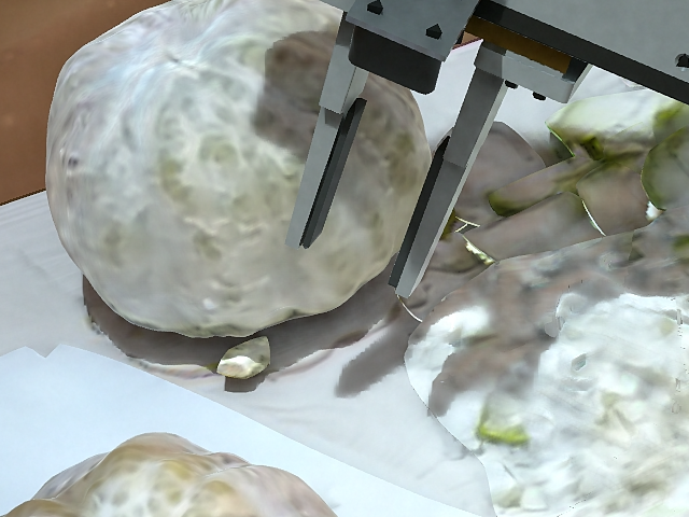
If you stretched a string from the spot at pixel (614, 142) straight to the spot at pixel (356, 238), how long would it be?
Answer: 10.6 cm.
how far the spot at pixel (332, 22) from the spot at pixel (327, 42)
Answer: 0.9 cm.
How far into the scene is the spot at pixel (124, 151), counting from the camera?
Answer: 68.1 cm.
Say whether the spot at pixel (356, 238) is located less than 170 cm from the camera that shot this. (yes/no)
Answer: Yes.
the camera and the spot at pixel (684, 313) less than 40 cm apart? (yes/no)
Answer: No.
